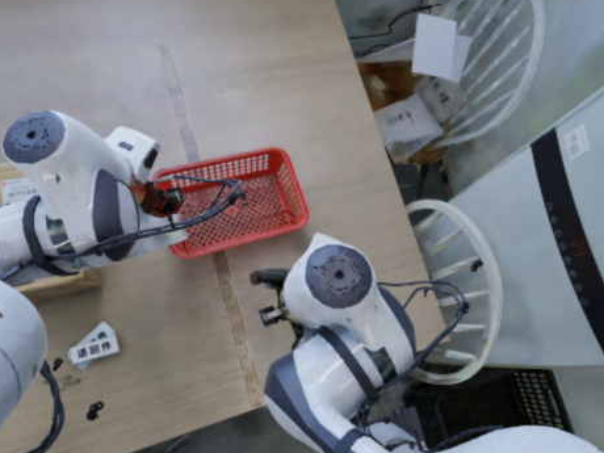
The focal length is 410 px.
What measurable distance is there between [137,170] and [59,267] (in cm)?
17.4

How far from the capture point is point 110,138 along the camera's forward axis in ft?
2.08

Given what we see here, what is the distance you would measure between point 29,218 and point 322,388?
0.37 m

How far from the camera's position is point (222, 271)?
2.886ft

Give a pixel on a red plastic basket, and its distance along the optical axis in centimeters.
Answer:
(276, 154), 89.5 centimeters

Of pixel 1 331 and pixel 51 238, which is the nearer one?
pixel 1 331

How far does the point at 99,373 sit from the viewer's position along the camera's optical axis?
0.79 meters

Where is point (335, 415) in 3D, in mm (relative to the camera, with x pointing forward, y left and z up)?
(372, -35, -182)

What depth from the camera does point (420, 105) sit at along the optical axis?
1.37m

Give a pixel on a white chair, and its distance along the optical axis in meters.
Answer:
[432,152], 1.397 meters

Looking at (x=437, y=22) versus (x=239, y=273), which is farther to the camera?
(x=437, y=22)

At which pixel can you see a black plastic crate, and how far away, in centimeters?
(426,402), 138.3 centimeters

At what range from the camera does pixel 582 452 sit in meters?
0.25

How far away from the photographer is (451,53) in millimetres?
1101

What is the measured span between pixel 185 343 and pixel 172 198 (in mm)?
296

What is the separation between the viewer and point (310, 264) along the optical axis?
0.41m

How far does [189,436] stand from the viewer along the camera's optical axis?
1422mm

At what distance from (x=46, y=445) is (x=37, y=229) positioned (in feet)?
0.80

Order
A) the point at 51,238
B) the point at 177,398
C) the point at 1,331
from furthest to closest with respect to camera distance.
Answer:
the point at 177,398 > the point at 51,238 > the point at 1,331

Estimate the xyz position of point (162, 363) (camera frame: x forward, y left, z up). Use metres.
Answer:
(0.807, 0.265, -0.275)
